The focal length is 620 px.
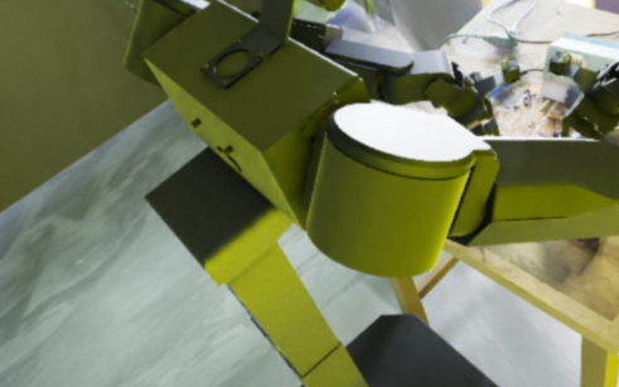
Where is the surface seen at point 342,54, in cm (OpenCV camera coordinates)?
(5.3, -22.7, 103.8)

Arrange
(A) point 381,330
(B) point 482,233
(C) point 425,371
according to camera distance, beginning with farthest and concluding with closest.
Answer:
(A) point 381,330, (C) point 425,371, (B) point 482,233

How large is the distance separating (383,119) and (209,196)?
24.6 cm

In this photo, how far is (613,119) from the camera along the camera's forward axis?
0.968 metres

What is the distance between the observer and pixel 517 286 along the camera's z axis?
38.22 inches

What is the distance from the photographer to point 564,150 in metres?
0.579

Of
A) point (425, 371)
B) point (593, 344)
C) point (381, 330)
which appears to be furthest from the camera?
point (381, 330)

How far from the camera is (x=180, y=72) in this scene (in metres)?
0.643

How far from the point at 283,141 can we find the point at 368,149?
0.316 ft

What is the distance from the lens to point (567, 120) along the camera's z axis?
0.987 metres

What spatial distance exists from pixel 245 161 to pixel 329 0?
0.563 feet

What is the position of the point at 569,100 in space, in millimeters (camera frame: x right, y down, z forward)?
(467, -167, 1151)

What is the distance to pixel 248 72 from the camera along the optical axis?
0.603 meters

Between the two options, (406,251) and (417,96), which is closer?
(406,251)

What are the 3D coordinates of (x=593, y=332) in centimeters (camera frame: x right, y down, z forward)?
(40.3, 19.8, 88.8)

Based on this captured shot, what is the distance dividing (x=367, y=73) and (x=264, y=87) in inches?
18.75

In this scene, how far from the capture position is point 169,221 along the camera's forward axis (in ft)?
2.227

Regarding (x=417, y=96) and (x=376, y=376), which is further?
(x=376, y=376)

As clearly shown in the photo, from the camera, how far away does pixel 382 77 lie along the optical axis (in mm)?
1033

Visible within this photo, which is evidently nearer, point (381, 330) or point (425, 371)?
point (425, 371)

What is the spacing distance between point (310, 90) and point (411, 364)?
110.4cm

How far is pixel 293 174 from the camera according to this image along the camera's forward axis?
55.5 cm

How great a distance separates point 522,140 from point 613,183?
0.094 metres
